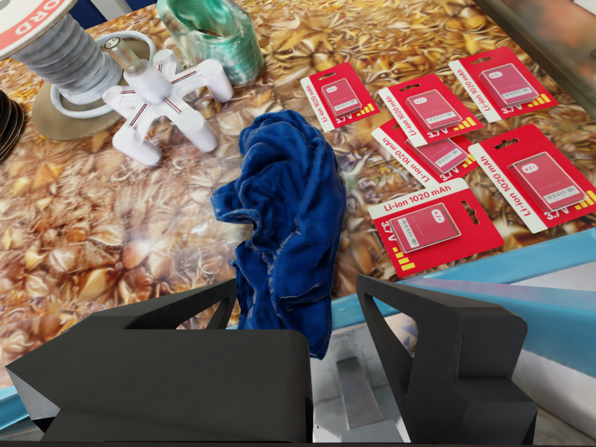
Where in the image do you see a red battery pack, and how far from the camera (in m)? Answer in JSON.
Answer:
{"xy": [424, 119], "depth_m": 0.205}

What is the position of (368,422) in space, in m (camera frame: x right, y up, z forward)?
(0.219, -0.620, 0.539)

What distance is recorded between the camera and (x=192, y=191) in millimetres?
238

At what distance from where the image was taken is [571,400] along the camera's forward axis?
1.667 feet

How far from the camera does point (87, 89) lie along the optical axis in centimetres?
30.0

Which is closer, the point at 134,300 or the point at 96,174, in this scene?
the point at 134,300

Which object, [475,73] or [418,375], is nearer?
[418,375]

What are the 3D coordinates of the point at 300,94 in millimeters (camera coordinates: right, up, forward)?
(3, 195, 261)

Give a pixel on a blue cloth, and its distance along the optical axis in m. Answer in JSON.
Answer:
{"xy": [295, 198], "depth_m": 0.171}

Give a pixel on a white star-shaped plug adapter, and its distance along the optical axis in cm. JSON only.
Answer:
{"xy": [166, 87], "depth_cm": 23.4}

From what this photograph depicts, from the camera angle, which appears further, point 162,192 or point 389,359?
point 162,192

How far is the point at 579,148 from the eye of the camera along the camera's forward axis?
18.9 centimetres

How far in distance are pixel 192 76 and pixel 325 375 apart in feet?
4.156

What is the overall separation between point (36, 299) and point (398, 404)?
0.409 meters

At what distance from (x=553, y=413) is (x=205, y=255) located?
117.0 centimetres

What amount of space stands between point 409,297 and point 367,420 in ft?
2.556

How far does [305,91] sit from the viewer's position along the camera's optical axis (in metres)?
0.260

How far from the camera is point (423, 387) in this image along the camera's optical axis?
6.3cm

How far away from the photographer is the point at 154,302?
6.6 cm

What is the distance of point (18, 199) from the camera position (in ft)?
0.906
